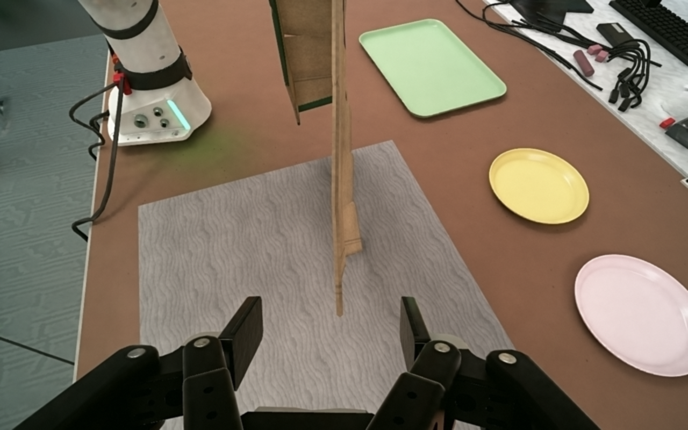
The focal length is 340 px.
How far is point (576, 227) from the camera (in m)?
0.632
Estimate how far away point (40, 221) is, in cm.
154.6
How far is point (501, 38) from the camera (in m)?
0.977
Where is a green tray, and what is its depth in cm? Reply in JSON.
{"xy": [435, 64], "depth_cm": 90.7}
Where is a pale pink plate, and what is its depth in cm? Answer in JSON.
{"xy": [625, 307], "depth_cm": 54.5}
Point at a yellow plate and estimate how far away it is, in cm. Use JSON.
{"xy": [526, 193], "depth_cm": 67.0}
